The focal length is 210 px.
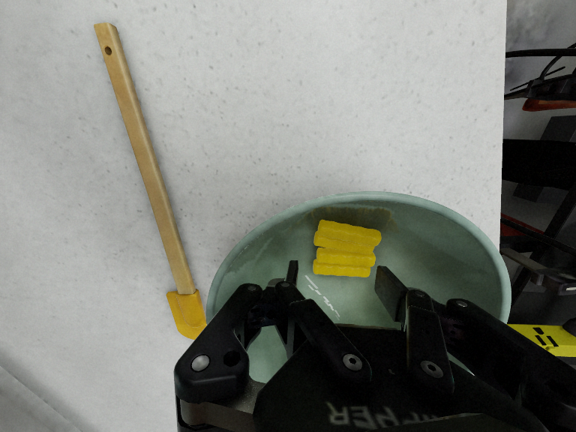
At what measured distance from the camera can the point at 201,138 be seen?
0.166 m

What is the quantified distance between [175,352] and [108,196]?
202 millimetres

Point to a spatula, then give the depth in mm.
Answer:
[122,80], 146 mm

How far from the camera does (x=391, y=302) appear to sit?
0.134m

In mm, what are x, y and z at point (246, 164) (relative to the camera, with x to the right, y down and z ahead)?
(-34, -42, 173)

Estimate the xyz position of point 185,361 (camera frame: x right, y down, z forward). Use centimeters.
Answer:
(-3.4, 4.8, 6.9)

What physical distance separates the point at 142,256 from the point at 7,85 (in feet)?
0.528

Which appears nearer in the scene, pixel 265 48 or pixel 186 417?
pixel 186 417

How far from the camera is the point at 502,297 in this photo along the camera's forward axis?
0.354 feet

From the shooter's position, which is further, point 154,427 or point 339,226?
point 154,427

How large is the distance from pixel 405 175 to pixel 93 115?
25.2 centimetres

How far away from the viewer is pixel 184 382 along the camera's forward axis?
64 millimetres

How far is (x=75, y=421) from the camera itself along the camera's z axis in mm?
324

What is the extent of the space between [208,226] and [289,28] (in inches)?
6.43

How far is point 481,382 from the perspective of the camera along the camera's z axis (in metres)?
0.070

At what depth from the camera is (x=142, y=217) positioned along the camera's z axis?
19.3cm

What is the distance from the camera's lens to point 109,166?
176mm

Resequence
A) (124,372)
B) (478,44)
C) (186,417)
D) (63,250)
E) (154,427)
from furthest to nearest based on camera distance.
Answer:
(154,427) → (124,372) → (63,250) → (478,44) → (186,417)
